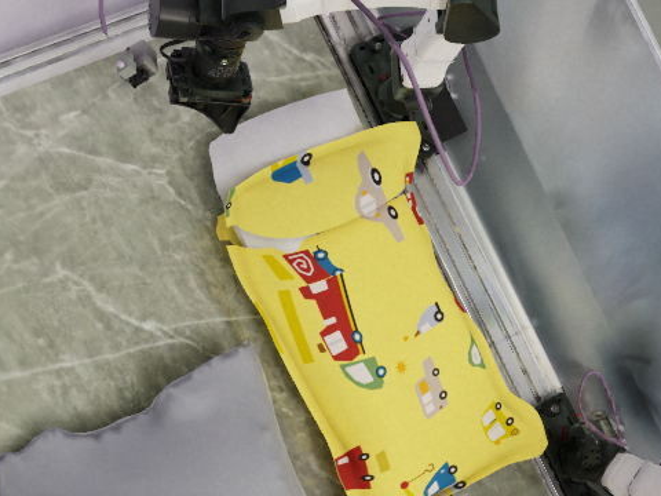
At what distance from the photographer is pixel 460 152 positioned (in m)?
1.48

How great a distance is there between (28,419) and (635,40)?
1.16 meters

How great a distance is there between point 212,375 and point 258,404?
0.07 m

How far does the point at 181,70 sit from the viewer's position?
1138 mm

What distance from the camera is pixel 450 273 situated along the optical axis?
4.725ft

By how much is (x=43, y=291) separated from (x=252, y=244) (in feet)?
0.93

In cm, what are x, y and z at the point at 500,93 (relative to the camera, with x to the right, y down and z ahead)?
(27.3, -24.9, 151.9)

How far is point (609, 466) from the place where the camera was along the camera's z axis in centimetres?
129.0

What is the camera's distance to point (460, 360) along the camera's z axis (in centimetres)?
130.8

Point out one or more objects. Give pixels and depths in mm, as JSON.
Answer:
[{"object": "yellow pillow", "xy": [446, 427], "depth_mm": 1280}]

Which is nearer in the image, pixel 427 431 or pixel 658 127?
pixel 427 431

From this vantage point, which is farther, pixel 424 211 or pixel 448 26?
pixel 424 211

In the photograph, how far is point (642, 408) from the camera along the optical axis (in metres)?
1.51

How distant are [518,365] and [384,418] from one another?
30.1 cm

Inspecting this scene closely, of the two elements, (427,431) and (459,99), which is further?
(459,99)

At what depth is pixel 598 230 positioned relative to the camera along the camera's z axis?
1.54 metres

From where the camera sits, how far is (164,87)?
4.386ft

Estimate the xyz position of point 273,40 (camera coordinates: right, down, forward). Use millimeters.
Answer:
(-86, -310, 1406)
